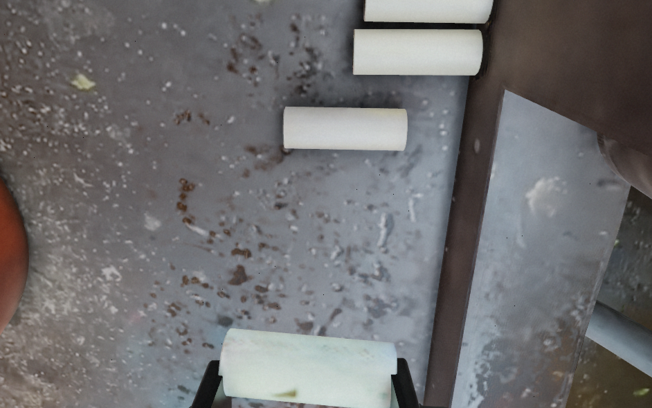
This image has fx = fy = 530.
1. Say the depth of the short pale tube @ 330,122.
I'd say 27.4 cm.
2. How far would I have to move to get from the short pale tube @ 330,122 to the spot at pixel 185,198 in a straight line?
About 10.3 cm apart.
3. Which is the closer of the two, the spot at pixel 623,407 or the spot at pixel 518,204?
Pretty sure it's the spot at pixel 518,204.
